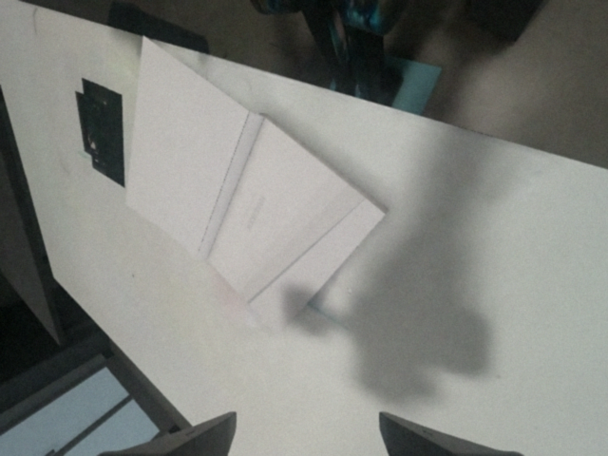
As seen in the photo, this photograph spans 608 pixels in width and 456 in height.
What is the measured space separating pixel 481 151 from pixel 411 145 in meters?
0.046

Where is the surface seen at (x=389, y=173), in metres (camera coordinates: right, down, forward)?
(0.072, -0.046, 0.205)

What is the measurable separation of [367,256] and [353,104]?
135mm

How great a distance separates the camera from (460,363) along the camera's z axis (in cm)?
22.3

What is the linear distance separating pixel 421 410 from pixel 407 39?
0.954 m

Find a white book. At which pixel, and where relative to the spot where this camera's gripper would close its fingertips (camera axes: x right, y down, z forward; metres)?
[258,242], offset (-0.055, -0.100, 0.135)

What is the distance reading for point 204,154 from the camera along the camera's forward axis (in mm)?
265

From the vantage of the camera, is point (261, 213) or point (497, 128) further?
point (497, 128)

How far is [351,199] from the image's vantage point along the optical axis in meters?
0.213

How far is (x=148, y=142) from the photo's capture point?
0.288m

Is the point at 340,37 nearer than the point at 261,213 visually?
No

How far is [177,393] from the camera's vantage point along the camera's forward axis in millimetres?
595

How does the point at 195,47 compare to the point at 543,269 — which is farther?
the point at 195,47

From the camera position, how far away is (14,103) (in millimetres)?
564

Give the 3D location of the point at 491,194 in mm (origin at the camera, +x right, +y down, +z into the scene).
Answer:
(134, -24, 175)

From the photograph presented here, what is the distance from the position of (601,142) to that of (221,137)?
941mm

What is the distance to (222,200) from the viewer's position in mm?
285

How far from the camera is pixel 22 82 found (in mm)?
510
